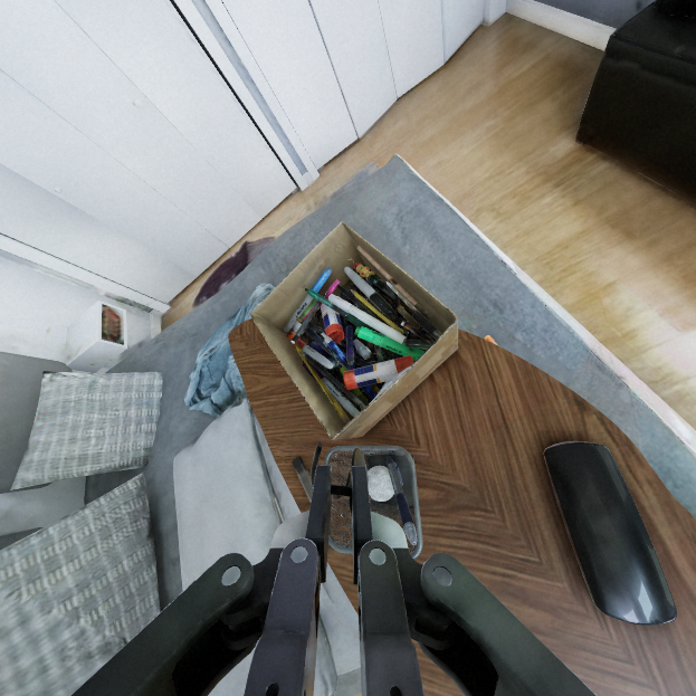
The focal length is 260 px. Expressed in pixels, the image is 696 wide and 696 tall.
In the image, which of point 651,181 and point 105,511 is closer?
point 105,511

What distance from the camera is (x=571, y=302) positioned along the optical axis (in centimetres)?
117.3

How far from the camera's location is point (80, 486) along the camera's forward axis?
1.319 metres

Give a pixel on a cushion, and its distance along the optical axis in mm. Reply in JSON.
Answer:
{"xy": [95, 420], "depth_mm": 1116}

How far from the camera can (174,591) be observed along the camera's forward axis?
0.928 m

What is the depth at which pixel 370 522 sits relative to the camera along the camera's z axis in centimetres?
9.9

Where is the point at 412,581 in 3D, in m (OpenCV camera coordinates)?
(0.020, 0.072, 0.083)

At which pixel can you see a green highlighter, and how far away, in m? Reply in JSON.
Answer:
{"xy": [378, 340], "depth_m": 0.377}

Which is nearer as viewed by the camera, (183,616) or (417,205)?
(183,616)

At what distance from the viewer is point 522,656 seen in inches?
2.49

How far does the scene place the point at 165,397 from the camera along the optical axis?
1.273 metres

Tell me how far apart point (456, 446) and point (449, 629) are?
304mm

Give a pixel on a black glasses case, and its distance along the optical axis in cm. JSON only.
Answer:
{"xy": [598, 523], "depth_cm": 27.1}

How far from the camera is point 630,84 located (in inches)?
40.11

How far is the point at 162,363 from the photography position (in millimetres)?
1379

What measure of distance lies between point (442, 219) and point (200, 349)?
3.999 ft

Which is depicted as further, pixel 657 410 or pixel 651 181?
pixel 651 181

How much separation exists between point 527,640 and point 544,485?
1.061ft

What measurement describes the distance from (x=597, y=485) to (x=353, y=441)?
28.2 cm

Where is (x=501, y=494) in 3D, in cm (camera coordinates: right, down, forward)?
(18.6, 17.7, 32.7)
